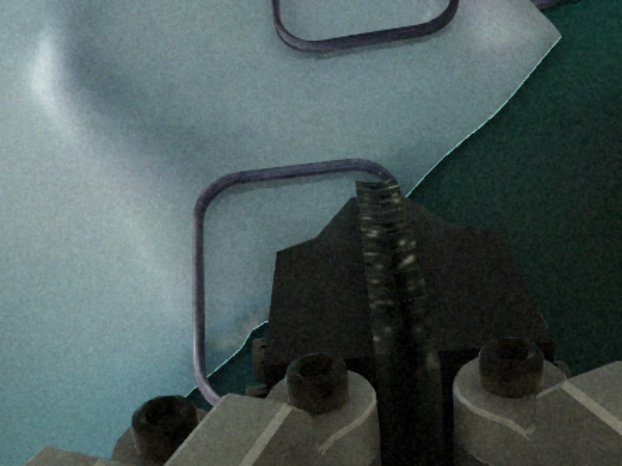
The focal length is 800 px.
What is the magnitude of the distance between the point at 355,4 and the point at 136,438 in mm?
116

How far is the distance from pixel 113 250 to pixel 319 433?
0.084 m

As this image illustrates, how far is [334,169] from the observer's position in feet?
0.456

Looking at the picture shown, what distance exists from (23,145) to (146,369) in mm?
54

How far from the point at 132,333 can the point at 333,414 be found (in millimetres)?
72

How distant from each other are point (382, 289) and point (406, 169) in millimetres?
59

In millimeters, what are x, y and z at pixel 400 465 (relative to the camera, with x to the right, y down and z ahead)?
(9, 24, 82)

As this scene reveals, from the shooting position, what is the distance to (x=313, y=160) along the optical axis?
0.144 meters

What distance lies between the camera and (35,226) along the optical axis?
144 millimetres

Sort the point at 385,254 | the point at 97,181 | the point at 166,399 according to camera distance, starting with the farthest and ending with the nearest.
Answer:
the point at 97,181
the point at 385,254
the point at 166,399

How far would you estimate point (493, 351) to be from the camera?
68mm

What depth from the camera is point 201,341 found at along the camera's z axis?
126 mm

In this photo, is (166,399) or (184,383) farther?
(184,383)

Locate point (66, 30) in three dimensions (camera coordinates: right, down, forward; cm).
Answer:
(-5.0, -4.2, 16.5)

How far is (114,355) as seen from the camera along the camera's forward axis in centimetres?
13.1

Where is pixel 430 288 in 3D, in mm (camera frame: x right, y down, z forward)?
(13, 6, 88)

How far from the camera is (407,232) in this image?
98mm

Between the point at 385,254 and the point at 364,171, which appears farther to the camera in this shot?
the point at 364,171

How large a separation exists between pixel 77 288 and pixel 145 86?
0.142 feet

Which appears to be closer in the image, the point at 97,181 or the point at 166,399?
the point at 166,399

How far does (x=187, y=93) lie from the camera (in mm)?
154

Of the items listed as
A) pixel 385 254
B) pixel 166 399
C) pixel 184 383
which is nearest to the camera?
pixel 166 399

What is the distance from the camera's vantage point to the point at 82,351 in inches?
5.19
